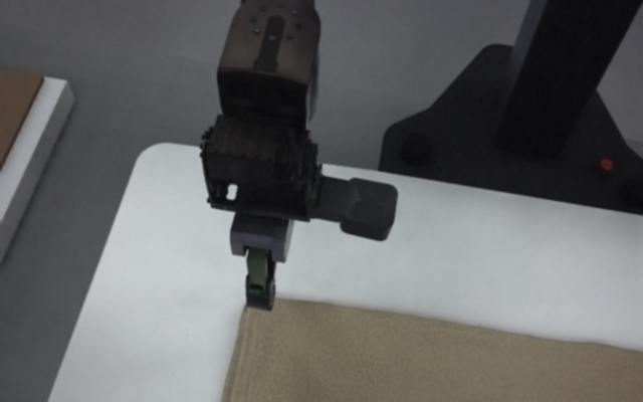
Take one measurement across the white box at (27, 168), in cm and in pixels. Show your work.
Physical size ≈ 10.1 cm
Edges: (6, 159), (41, 175)
Apparent size = sqrt((41 - 6)^2 + (175 - 159)^2) = 38 px
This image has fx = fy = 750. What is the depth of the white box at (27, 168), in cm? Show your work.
Distance = focal length * physical size / apparent size = 750 * 10.1 / 38 = 199.3 cm
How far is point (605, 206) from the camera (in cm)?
157.1
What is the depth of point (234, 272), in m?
0.970
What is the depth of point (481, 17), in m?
2.273
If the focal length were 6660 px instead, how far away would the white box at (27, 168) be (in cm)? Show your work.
Distance = focal length * physical size / apparent size = 6660 * 10.1 / 38 = 1770.2 cm
